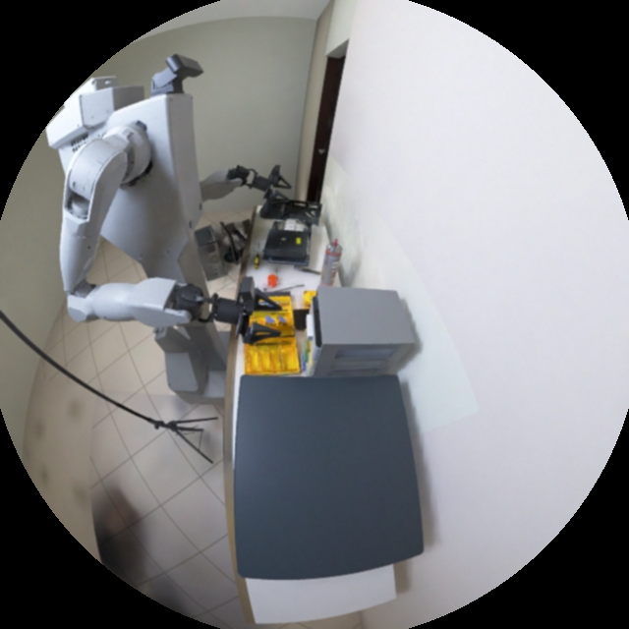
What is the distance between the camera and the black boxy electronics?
The black boxy electronics lies at roughly 811 mm from the camera.

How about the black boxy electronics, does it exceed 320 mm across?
no

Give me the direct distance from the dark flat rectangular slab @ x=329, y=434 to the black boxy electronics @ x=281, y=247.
The distance from the dark flat rectangular slab @ x=329, y=434 to the black boxy electronics @ x=281, y=247 is 659 mm.

